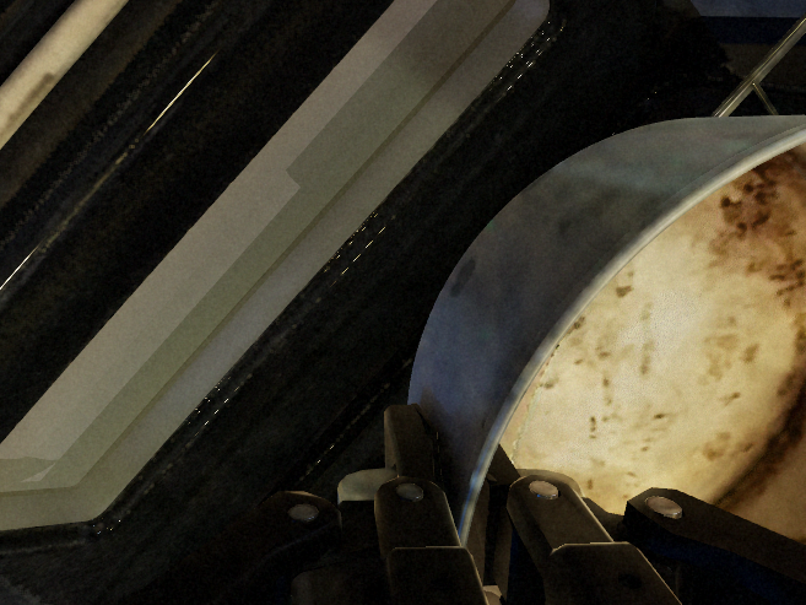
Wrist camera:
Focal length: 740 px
Question: In this image, how far are the gripper's fingertips from the oven rack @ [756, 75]? Measure in inches.
Answer: ~10.1 in

